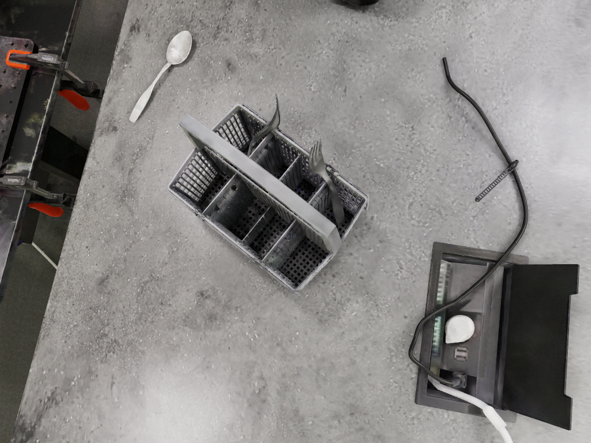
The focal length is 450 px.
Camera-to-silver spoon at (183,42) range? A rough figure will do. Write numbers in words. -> Seventy-four centimetres.
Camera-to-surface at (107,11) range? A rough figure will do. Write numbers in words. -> One hundred eighty-eight centimetres.
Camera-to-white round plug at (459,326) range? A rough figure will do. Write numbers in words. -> Sixty-four centimetres.
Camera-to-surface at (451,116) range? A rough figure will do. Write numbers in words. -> Sixty-nine centimetres.
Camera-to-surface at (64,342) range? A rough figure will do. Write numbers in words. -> Sixty-seven centimetres.
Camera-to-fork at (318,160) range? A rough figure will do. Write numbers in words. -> Fifty-five centimetres.
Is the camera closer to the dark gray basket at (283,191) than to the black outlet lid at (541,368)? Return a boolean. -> True
